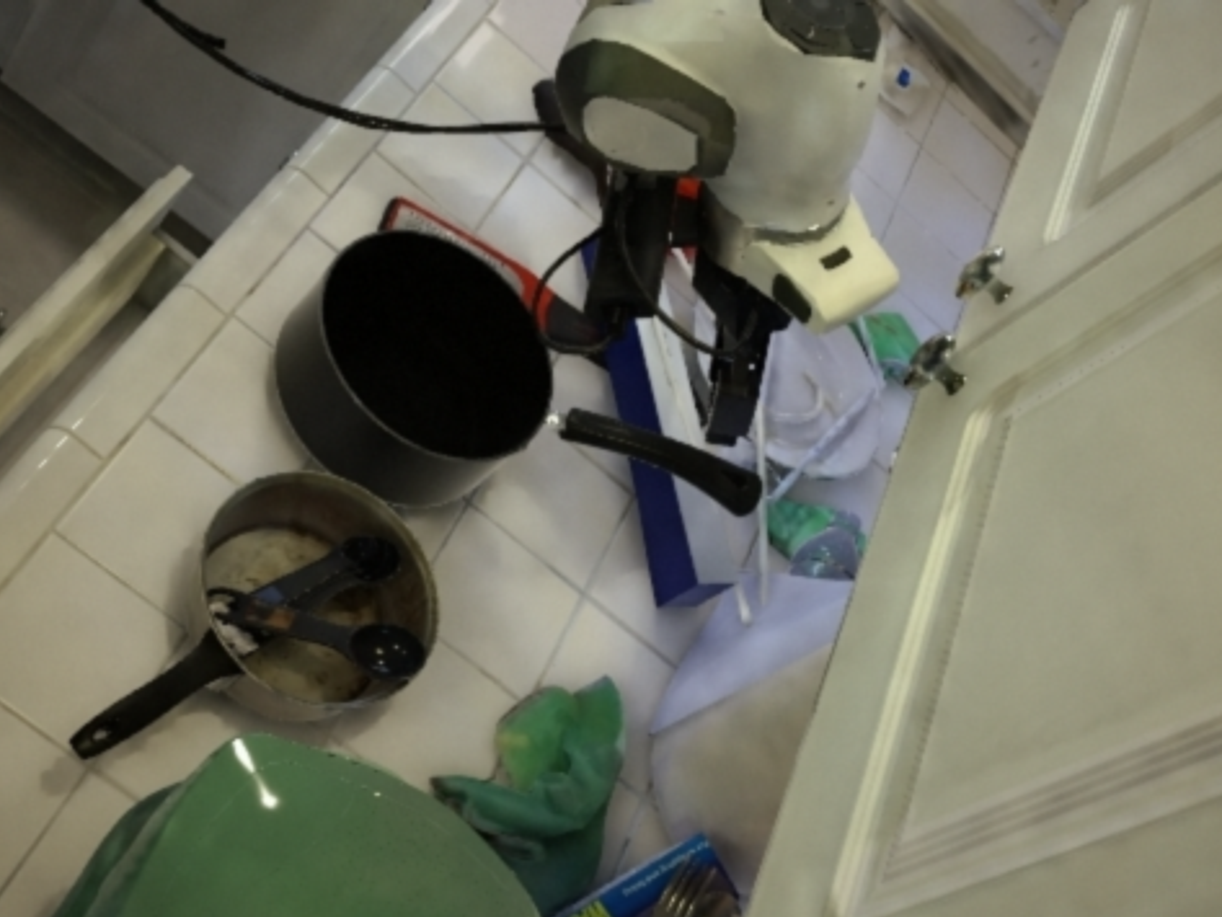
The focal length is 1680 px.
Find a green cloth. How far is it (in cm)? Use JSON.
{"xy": [561, 838], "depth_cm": 111.4}
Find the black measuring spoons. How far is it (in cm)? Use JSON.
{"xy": [280, 608], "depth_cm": 105.5}
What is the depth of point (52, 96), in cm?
214.7
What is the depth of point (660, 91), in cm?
90.1
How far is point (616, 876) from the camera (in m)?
1.15
